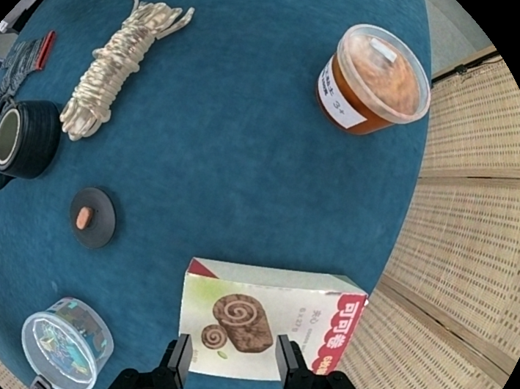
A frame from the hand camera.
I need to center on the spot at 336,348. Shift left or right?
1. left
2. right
2. right
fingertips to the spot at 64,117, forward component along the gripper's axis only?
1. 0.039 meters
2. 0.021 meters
2. 0.021 meters
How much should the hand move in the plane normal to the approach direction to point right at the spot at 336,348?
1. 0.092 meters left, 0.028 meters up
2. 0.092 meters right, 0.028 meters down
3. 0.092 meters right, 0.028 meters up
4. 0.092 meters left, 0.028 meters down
2. 0.092 meters right, 0.028 meters down
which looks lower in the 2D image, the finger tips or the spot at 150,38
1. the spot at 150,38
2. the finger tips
2. the finger tips
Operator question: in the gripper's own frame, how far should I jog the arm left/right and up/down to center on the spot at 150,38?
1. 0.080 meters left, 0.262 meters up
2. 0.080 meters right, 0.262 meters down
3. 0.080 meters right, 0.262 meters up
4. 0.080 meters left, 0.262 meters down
1. 0.080 meters left, 0.262 meters up
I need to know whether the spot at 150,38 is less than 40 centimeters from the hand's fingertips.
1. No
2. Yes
2. Yes
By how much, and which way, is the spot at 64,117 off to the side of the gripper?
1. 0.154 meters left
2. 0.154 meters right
1. 0.154 meters left
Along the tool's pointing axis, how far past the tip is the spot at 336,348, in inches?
0.7 inches
